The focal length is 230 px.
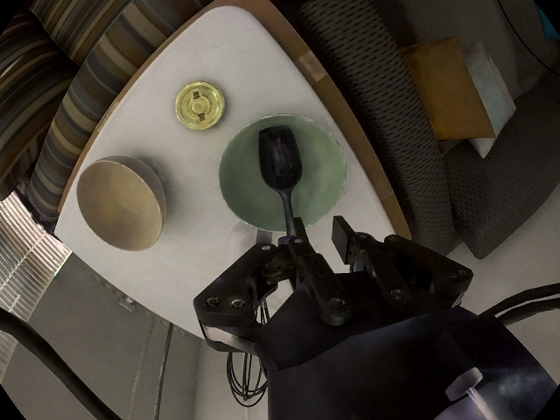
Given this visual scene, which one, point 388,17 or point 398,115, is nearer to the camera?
point 398,115

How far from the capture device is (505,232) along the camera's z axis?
38.1 cm

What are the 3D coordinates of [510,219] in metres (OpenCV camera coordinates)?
(0.577, 0.023, 0.357)

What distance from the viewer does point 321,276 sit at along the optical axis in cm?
8.9

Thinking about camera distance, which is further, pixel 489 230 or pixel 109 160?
pixel 489 230

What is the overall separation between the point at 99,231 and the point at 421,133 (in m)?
0.587

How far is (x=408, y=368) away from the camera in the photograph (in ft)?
0.099

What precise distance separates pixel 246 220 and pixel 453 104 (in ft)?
1.705

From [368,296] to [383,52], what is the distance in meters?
0.375

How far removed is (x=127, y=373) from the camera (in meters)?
0.568

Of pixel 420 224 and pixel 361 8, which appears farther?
pixel 420 224

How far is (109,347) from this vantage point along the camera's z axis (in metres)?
0.578

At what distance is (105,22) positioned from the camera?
30.5 cm

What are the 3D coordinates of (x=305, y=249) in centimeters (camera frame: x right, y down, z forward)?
(1.4, 2.1, 11.7)

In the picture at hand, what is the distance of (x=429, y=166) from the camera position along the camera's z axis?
39.3 centimetres

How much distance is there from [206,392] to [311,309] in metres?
1.058

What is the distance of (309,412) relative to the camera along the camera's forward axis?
32 mm

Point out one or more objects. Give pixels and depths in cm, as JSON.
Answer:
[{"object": "round yellow disc", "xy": [201, 108], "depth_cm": 25.8}, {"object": "beige bowl", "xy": [129, 206], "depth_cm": 32.6}, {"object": "black spoon", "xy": [285, 172], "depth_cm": 29.6}, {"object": "black whisk", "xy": [245, 358], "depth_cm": 17.4}]
